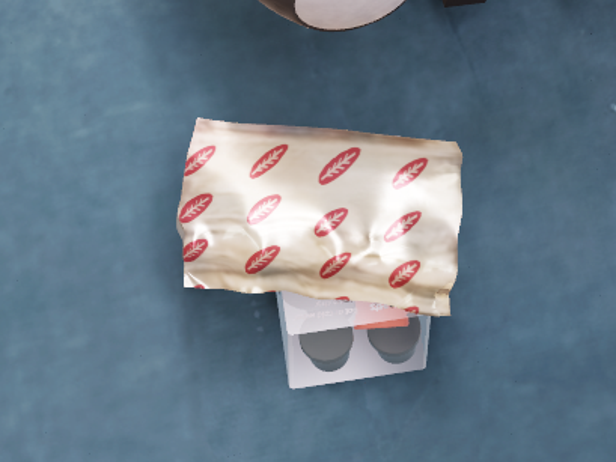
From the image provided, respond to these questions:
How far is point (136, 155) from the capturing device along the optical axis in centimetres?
151.4

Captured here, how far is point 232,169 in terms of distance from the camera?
4.551 ft

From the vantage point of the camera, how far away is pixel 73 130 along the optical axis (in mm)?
1522

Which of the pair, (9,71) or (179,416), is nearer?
(179,416)

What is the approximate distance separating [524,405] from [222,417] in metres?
0.168

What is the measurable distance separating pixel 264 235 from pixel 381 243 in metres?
0.063

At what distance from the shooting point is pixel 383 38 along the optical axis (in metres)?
1.547

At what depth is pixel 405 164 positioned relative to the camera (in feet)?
4.575

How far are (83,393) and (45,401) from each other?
2.1 cm

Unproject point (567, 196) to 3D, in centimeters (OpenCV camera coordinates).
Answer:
(15.0, -2.0, 150.2)

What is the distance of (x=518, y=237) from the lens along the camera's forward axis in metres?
1.491

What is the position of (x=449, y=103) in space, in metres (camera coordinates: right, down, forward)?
(0.083, -0.075, 1.528)

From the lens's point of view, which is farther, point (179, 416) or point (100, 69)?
point (100, 69)

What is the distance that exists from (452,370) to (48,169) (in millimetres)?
264

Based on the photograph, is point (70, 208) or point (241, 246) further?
point (70, 208)

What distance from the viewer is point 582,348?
146.2 cm

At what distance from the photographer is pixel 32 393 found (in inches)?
57.16

